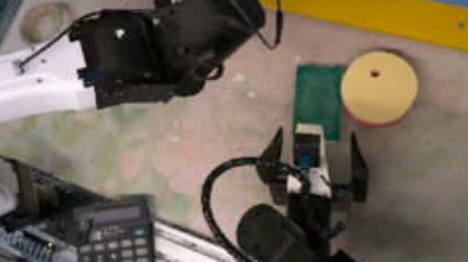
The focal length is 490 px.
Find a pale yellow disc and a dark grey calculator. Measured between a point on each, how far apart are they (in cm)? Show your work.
Pale yellow disc: at (391, 79), depth ≈ 70.1 cm
Dark grey calculator: at (115, 239), depth ≈ 74.1 cm
Gap across the image ≈ 47.0 cm
Depth gap = 74.1 - 70.1 = 4.0 cm
Total distance = √(gap across the image² + depth gap²) = √(47.0² + 4.0²) = 47.2 cm
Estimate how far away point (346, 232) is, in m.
0.678
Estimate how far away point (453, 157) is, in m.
0.675
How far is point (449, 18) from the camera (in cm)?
73.1
